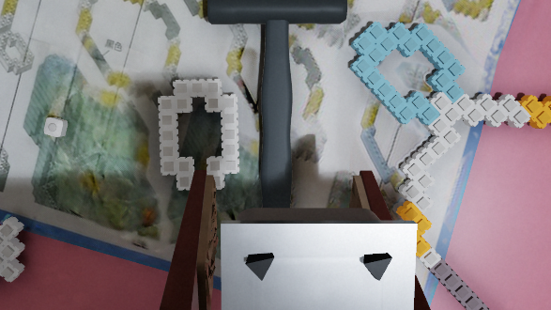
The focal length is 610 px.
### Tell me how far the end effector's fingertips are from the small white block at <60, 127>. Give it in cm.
9.2 cm

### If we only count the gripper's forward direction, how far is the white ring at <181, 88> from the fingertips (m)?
0.053 m

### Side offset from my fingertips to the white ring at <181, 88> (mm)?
left 34 mm

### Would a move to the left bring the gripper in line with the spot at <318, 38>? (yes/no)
no

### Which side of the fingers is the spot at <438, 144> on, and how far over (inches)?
right 2.3 in

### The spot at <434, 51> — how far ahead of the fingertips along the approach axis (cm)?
5.8 cm

